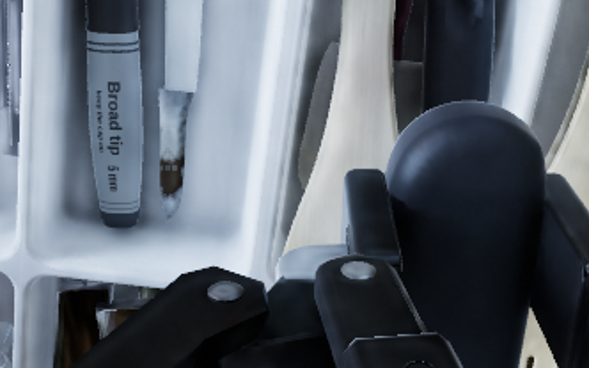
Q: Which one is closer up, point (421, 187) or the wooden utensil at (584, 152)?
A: point (421, 187)
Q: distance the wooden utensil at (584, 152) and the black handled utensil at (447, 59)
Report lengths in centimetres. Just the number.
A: 6.4
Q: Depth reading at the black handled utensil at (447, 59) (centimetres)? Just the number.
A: 34.6
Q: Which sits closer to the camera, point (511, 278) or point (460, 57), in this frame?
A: point (511, 278)
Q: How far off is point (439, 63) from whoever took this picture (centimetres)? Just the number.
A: 34.7
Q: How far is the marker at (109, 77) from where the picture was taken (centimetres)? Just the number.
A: 36.0
